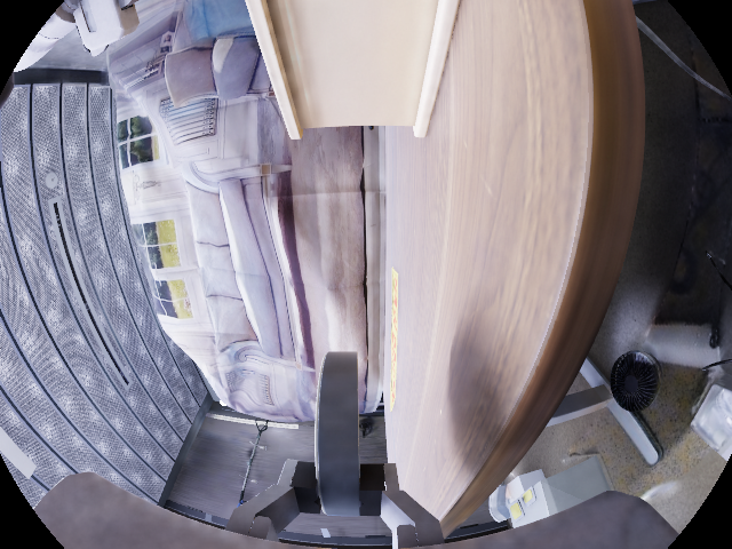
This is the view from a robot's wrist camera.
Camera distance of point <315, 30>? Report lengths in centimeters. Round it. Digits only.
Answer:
12
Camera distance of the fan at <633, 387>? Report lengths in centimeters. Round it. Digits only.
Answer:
54
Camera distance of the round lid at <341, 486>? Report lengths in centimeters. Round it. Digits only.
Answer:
8
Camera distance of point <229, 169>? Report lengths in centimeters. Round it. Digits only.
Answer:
58
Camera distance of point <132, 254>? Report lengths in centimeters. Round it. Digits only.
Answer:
136
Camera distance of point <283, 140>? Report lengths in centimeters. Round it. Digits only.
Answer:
57
